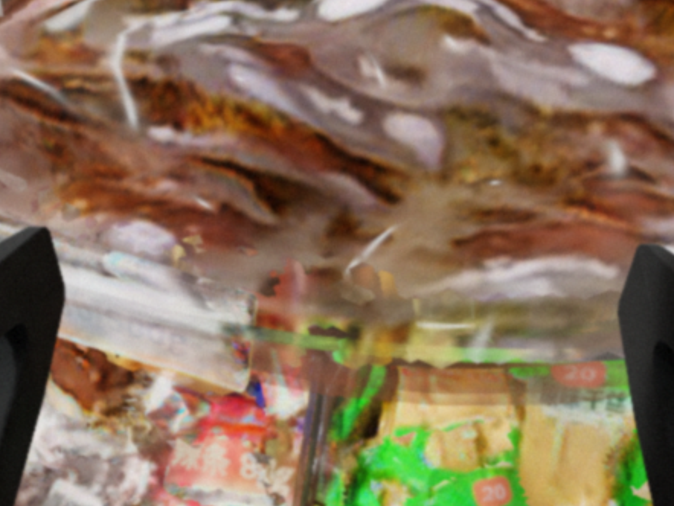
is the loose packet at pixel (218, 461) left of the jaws yes
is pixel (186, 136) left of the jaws yes
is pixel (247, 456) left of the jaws yes
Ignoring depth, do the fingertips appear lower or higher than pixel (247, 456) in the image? higher
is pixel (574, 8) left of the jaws no
